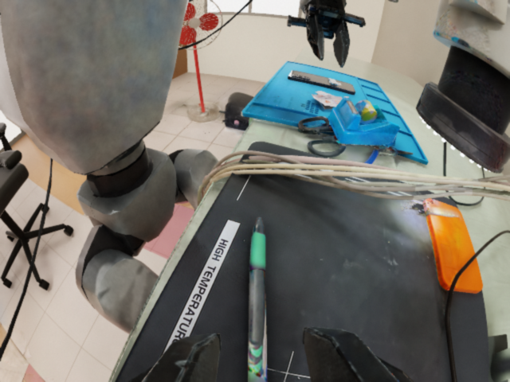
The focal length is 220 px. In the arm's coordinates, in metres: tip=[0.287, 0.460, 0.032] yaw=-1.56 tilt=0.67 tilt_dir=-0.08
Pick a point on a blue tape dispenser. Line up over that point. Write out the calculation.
Blue tape dispenser: pixel (349, 126)
Going straight down, the gripper lands at: (254, 343)
Error right in the picture ≈ 0.110 m
Error up in the picture ≈ 0.211 m
Picture right, in the arm's axes = (cos(yaw), sin(yaw)) = (cos(-1.56), sin(-1.56)) = (0.011, -1.000)
Picture up, in the arm's axes = (-sin(yaw), cos(yaw)) = (1.000, 0.011)
Move = error right × picture right + error up × picture up = 0.110 × (0.011, -1.000) + 0.211 × (1.000, 0.011) = (0.212, -0.108) m
Target = tip + move = (0.287, 0.460) + (0.212, -0.108) = (0.499, 0.352) m
Length of the move = √(0.212² + (-0.108)²) = 0.238 m
Lined up already (within 0.02 m)? 0.238 ≥ 0.02, so no
